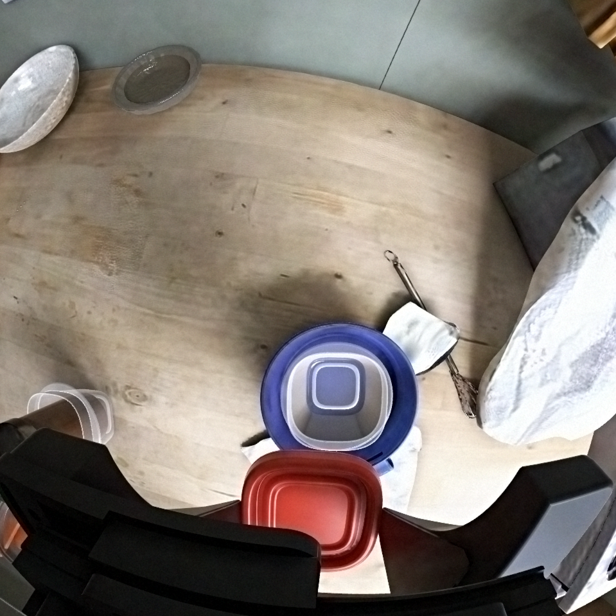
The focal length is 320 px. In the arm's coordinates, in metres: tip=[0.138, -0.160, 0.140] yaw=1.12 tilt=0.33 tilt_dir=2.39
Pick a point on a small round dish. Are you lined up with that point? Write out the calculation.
Small round dish: at (140, 76)
Where the gripper would land: (300, 444)
Error right in the picture ≈ -0.192 m
Error up in the picture ≈ 0.347 m
Picture right, in the arm's axes = (cos(yaw), sin(yaw)) = (cos(1.12), sin(1.12)) = (0.436, 0.900)
Picture up, in the arm's axes = (-sin(yaw), cos(yaw)) = (-0.900, 0.436)
Move = error right · picture right + error up · picture up = -0.192 · (0.436, 0.900) + 0.347 · (-0.900, 0.436) = (-0.396, -0.022) m
Goal = tip + move = (0.138, -0.160) + (-0.396, -0.022) = (-0.258, -0.182) m
Distance to move = √((-0.396)² + (-0.022)²) = 0.397 m
Lined up (within 0.02 m)? 0.397 ≥ 0.02, so no
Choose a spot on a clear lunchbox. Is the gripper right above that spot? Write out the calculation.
Clear lunchbox: at (315, 391)
Where the gripper would land: (300, 444)
Error right in the picture ≈ 0.011 m
Error up in the picture ≈ 0.039 m
Picture right, in the arm's axes = (cos(yaw), sin(yaw)) = (cos(1.12), sin(1.12)) = (0.436, 0.900)
Picture up, in the arm's axes = (-sin(yaw), cos(yaw)) = (-0.900, 0.436)
Move = error right · picture right + error up · picture up = 0.011 · (0.436, 0.900) + 0.039 · (-0.900, 0.436) = (-0.030, 0.027) m
Goal = tip + move = (0.138, -0.160) + (-0.030, 0.027) = (0.108, -0.133) m
Distance to move = √((-0.030)² + 0.027²) = 0.040 m
Lined up (within 0.02 m)? 0.040 ≥ 0.02, so no
